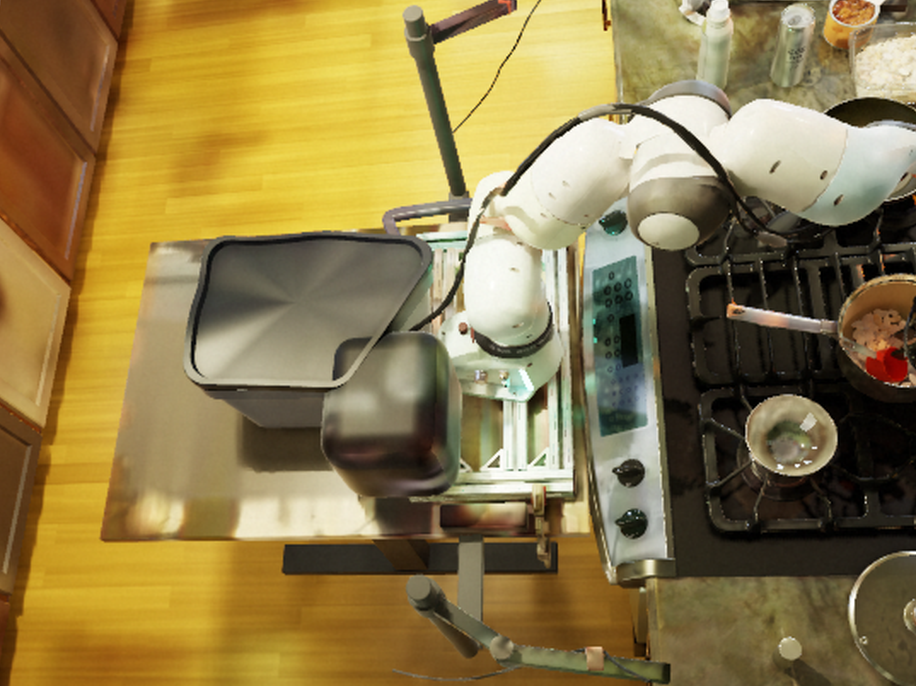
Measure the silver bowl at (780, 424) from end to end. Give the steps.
Physical size: about 11.9 cm
Endpoints: (791, 394), (791, 477)
Size in the image = 477 - 394 = 83 px
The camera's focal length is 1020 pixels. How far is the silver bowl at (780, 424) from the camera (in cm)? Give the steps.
Distance = focal length * physical size / size in the image = 1020 * 11.9 / 83 = 146.2 cm
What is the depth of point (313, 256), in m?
1.693
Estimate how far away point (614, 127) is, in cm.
122.3
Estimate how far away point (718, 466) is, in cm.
156.0
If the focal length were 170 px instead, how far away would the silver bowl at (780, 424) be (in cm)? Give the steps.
Distance = focal length * physical size / size in the image = 170 * 11.9 / 83 = 24.4 cm
